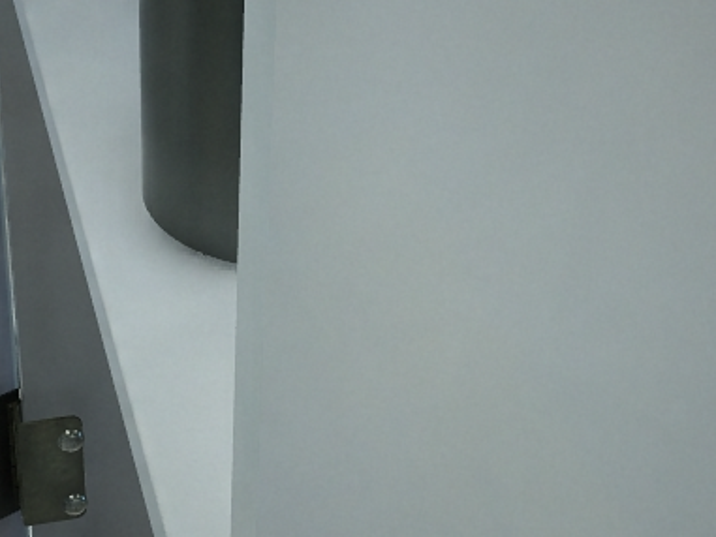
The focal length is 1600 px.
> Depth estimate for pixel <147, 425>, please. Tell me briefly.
Looking through the camera, pixel <147, 425> is about 20.8 cm away.
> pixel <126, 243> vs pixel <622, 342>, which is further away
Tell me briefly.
Comparing how far pixel <126, 243> and pixel <622, 342> are from the camera, the farther is pixel <126, 243>.
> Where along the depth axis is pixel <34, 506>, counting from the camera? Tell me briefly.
The distance from the camera to pixel <34, 506> is 45.3 cm.
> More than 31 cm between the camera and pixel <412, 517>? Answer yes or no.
no
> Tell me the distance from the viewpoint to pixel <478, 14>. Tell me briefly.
Pixel <478, 14> lies at roughly 10.8 cm from the camera.
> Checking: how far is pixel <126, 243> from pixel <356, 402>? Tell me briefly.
The distance from pixel <126, 243> to pixel <356, 402> is 12.1 cm.
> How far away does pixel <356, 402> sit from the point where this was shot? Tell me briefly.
Pixel <356, 402> has a depth from the camera of 12.6 cm.
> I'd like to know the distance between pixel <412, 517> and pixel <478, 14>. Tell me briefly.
The segment joining pixel <412, 517> and pixel <478, 14> has a length of 4.7 cm.
